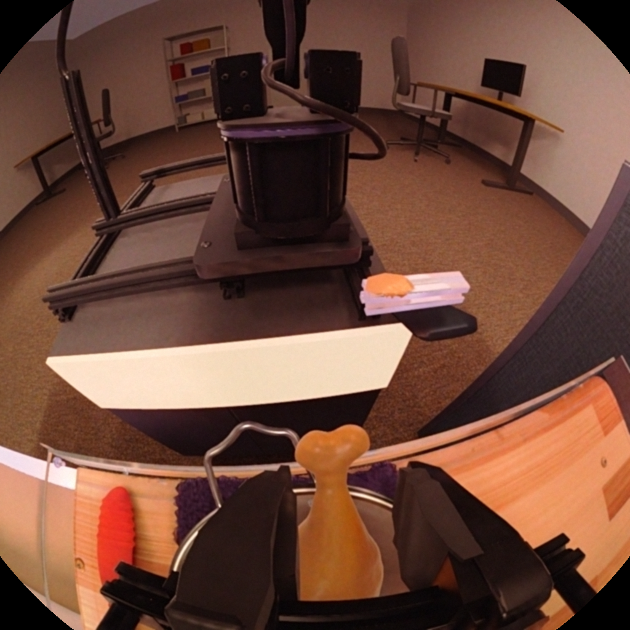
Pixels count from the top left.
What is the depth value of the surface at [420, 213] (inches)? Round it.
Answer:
I'd say 53 in.
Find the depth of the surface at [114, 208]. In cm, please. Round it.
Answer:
Roughly 28 cm.
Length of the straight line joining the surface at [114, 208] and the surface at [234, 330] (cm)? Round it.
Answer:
My estimate is 27 cm.
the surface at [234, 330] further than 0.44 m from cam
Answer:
No
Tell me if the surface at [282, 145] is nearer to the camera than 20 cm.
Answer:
Yes
